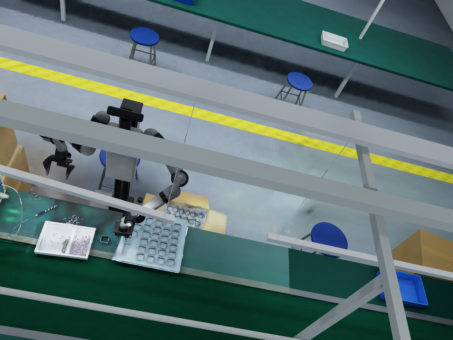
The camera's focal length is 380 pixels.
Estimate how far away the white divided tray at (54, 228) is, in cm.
199.5
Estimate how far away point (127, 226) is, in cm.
195.2
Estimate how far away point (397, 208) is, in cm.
116.4
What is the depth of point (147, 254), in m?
2.133
